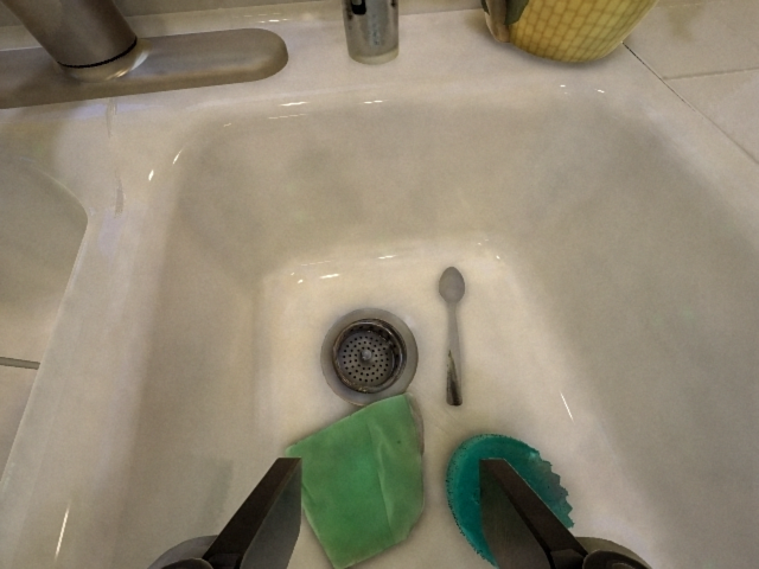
Operator: the depth at the sink strainer near column 364, row 356? Reply in plain English.
Robot: Estimated at 32.5 cm.
Operator: Tell me how much farther the gripper must advance to line up with the metal spoon near column 457, row 287. Reply in plain English.
Robot: About 25.9 cm.
Operator: Does the green cloth near column 358, row 472 appear on the left or right relative to the tool tip? Reply in plain English.
Robot: The answer is left.
Operator: In the wrist camera's image, what's the vertical gap between the metal spoon near column 457, row 287 and the gripper's pointing direction? Reply in plain English.
Robot: Should be 9.0 cm up.
Operator: Which way must you shift to be aligned with the sink strainer near column 364, row 356: left or right? Reply in plain English.
Robot: Left, that's it.
Operator: Could you tell me how far to the left or right the metal spoon near column 457, row 287 is from the fingers? Reply in plain English.
Robot: Something like 9.8 cm right.
Operator: Can you confirm point column 327, row 551 lies to the right of the end effector? Write 1 for yes and 0 for no.
Robot: 0
